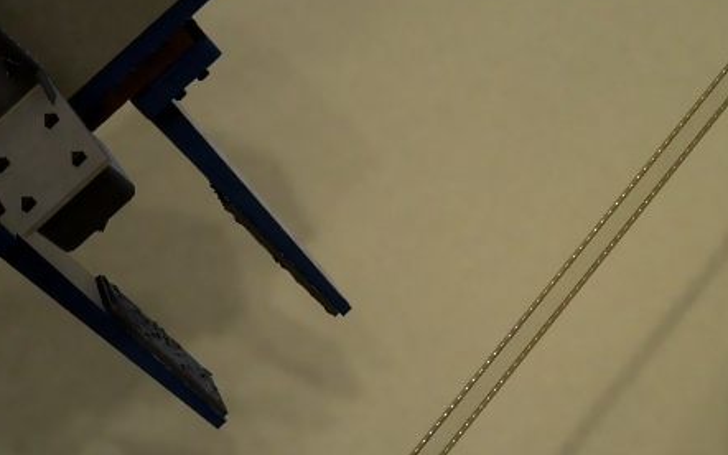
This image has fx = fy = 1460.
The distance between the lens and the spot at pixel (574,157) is 51 cm.
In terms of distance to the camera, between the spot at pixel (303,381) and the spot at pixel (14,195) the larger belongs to the spot at pixel (303,381).
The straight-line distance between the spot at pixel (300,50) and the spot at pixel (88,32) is 20 cm.
